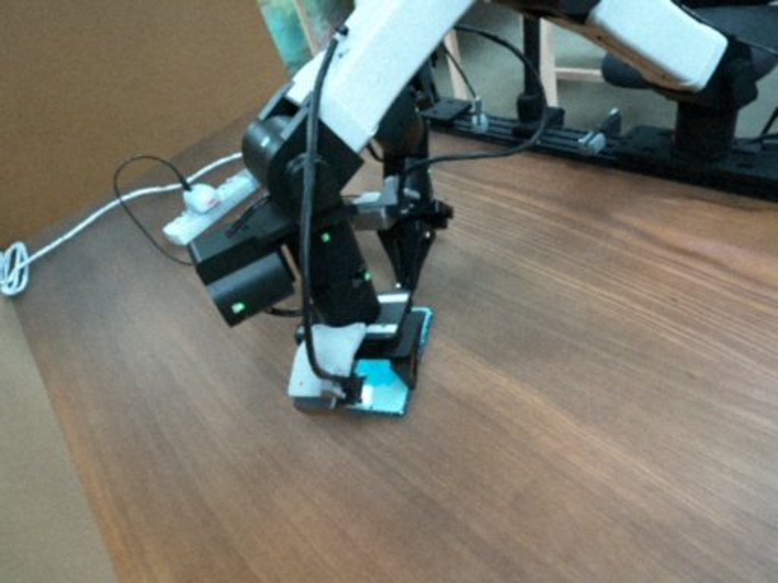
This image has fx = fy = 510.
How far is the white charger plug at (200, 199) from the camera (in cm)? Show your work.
Actual span ~ 6.1 cm
Edge pixels: (184, 199), (220, 199)
Span in pixels = 220 - 184 = 36 px
Depth = focal length * actual span / span in pixels = 510 * 6.1 / 36 = 86.4 cm
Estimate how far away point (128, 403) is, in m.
0.626
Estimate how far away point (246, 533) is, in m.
0.455
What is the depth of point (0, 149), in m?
1.014
